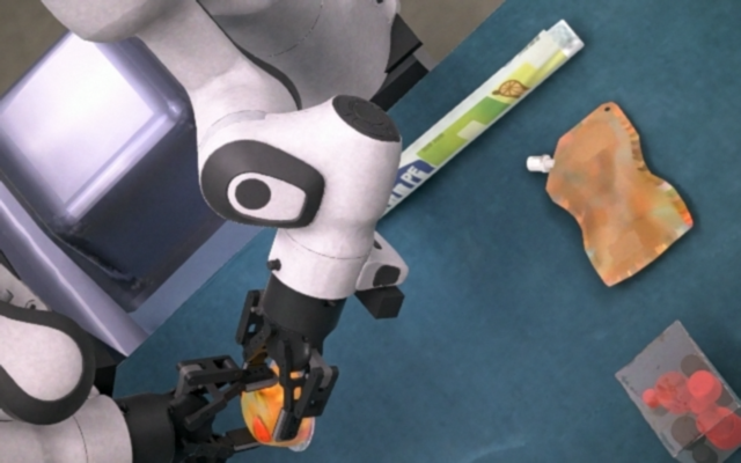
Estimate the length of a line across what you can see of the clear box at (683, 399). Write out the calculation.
True size ≈ 13.0 cm
Opposite edges: (644, 348), (728, 457)
Size in the image = √((728 − 644)² + (457 − 348)²) = 138 px
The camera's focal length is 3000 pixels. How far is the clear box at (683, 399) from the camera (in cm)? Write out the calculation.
Depth = focal length × true size ÷ size in the image = 3000 × 13.0 ÷ 138 = 282.6 cm
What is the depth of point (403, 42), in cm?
314.1
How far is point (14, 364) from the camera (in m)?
2.62
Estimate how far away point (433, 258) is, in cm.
304.4
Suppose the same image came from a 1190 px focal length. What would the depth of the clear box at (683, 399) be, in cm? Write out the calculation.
Depth = focal length × true size ÷ size in the image = 1190 × 13.0 ÷ 138 = 112.1 cm
